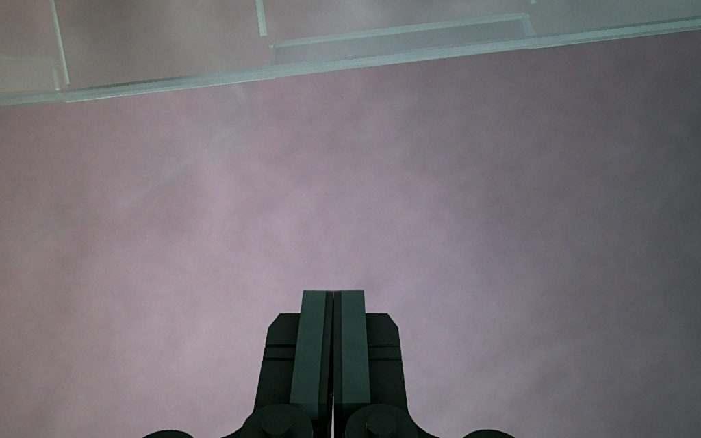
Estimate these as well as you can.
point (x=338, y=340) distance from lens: 0.144 m
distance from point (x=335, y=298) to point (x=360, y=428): 0.038 m
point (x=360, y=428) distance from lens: 0.123 m
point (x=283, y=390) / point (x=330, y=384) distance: 0.012 m
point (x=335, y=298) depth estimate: 0.156 m
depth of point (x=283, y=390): 0.138 m
